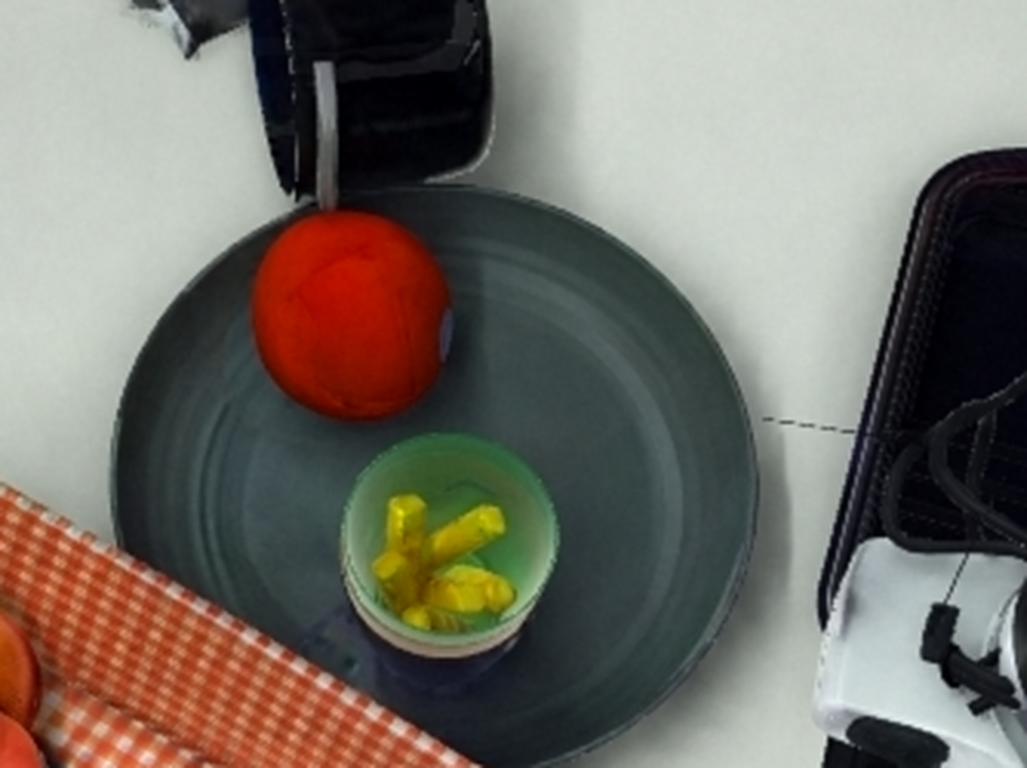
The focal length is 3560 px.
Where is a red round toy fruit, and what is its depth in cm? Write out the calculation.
Location: (358, 330)
Endpoints: (352, 211), (352, 420)
Apparent span = 420 - 211 = 209 px
True span ≈ 8.0 cm
Depth = focal length · true span / apparent span = 3560 · 8.0 / 209 = 136.3 cm
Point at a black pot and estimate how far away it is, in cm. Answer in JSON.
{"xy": [342, 72], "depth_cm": 135.7}
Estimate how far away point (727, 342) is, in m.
1.46
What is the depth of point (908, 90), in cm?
150.5
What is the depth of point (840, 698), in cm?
106.7
